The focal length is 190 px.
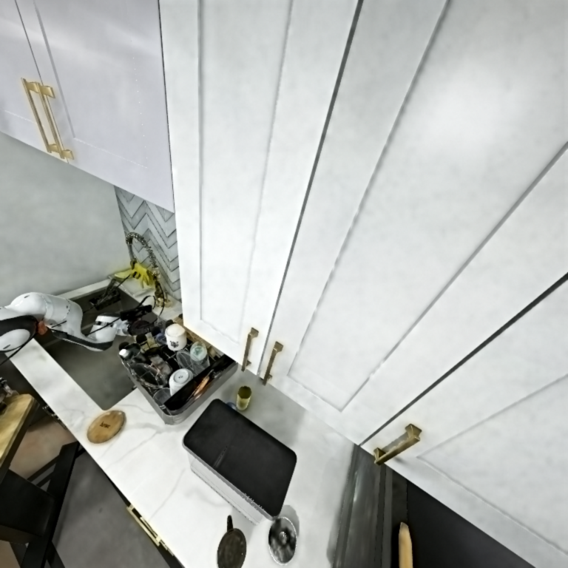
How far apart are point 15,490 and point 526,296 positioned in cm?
168.7

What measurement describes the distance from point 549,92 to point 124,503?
6.763 feet

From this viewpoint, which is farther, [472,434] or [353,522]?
[353,522]

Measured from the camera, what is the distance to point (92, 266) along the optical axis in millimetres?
1140

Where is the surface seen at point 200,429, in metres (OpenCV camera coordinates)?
(-0.225, 0.389, 0.520)

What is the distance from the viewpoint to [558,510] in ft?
1.023

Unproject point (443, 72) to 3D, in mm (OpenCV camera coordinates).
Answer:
(156, -207, 190)

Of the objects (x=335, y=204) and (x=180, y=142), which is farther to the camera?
(x=180, y=142)

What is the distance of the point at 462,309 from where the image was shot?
0.258 metres

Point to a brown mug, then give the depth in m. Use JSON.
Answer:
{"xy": [232, 541], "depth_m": 0.489}

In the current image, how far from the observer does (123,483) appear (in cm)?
58.0

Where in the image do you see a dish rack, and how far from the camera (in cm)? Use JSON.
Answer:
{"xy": [175, 407], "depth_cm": 70.0}

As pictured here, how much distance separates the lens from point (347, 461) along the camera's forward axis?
751 mm

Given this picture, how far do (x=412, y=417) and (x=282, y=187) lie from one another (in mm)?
474

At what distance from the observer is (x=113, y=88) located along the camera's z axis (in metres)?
0.387

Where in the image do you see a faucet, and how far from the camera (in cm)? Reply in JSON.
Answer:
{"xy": [156, 275], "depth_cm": 104.0}

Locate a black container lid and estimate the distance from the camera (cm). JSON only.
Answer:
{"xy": [252, 475], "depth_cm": 46.8}

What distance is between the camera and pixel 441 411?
33.3cm

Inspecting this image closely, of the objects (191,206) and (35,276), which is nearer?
(191,206)

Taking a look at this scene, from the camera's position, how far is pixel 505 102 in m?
0.180

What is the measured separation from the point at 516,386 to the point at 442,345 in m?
0.098
